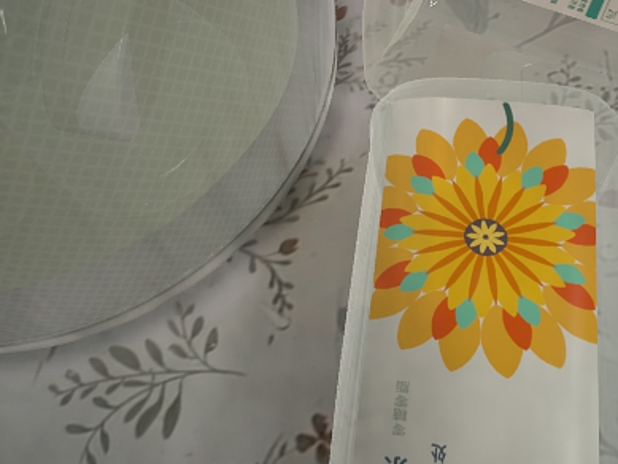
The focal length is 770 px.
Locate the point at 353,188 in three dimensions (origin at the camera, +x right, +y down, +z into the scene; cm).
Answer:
(1.4, -1.4, 24.4)

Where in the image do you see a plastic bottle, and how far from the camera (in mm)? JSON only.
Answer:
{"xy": [525, 285], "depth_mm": 158}

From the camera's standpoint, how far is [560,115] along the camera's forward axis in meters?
0.172

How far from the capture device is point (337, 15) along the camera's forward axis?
0.893 ft

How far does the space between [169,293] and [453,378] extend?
0.105 meters

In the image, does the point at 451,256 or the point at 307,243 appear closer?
the point at 451,256

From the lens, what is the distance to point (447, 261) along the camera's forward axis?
0.530ft

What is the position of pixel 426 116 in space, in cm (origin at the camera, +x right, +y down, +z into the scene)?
(2.7, -2.7, 17.6)

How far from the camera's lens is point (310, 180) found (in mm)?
247

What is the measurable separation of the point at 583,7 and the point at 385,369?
0.348 ft

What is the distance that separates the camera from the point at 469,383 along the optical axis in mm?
152

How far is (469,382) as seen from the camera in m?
0.152

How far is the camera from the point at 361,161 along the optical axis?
248 millimetres

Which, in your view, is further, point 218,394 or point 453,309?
point 218,394

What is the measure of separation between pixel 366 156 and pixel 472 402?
0.114m

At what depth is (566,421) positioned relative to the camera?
0.485 feet

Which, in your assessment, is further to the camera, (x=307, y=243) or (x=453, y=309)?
(x=307, y=243)

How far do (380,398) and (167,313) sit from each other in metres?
0.098
